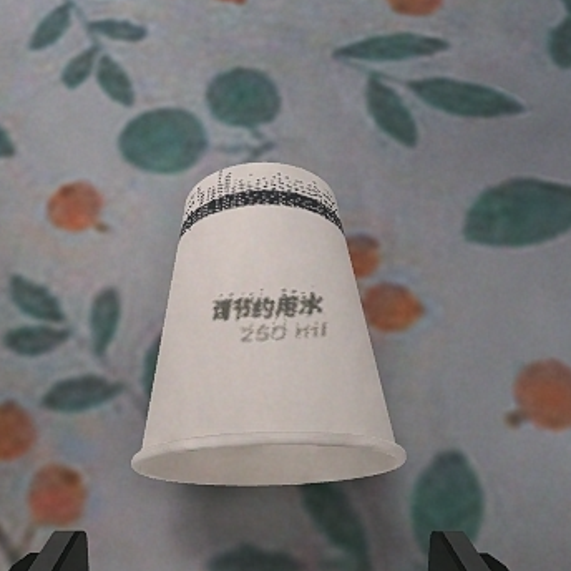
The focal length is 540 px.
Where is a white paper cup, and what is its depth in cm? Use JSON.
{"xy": [302, 412], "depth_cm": 12.3}
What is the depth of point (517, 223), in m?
0.213
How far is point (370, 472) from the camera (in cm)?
16.6
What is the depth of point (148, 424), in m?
0.143
